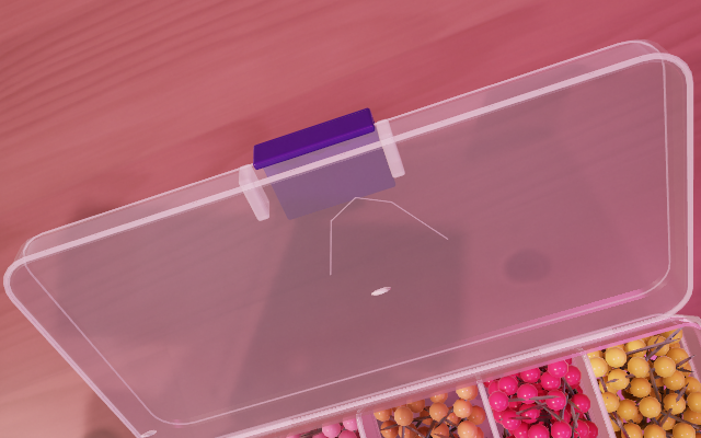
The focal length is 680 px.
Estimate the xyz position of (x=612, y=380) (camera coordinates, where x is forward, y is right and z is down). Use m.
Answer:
(0.144, 0.055, 0.034)

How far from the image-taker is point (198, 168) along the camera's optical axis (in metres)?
0.18

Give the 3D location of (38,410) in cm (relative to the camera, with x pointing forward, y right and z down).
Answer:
(17.9, -8.1, 5.0)

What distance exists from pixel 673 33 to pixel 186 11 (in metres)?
0.12

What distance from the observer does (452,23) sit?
173 mm

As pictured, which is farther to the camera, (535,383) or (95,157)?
(95,157)

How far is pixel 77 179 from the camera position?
7.25 inches

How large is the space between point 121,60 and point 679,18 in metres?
0.14

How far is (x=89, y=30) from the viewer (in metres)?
0.19

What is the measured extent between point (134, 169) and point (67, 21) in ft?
0.15

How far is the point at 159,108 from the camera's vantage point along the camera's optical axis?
0.18 m

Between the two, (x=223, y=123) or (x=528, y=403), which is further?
(x=223, y=123)

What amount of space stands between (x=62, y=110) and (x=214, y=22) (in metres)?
0.05

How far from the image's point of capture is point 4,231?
0.19m

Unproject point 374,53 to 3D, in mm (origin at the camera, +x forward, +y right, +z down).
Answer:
(175, 6, -42)

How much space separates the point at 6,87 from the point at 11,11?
0.02m

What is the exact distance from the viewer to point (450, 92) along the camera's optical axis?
171mm

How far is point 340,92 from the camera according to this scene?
0.576 feet

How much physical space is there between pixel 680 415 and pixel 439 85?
0.308 feet

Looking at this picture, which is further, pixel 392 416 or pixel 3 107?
pixel 3 107

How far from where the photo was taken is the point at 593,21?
0.17 metres
